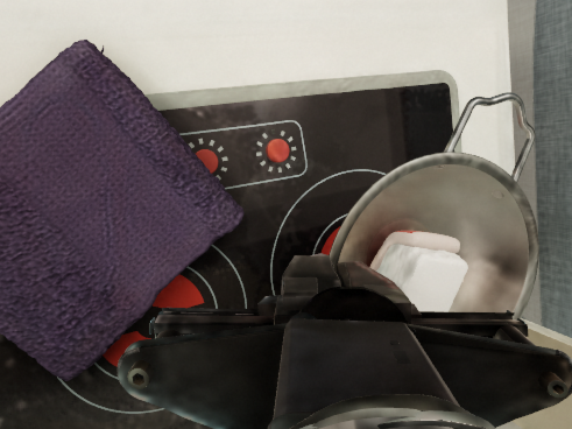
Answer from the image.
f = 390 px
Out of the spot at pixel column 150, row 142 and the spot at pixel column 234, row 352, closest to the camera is the spot at pixel column 234, row 352.
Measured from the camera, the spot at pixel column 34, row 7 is 16.4 cm away.
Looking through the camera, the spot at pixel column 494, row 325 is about 10.0 cm away.
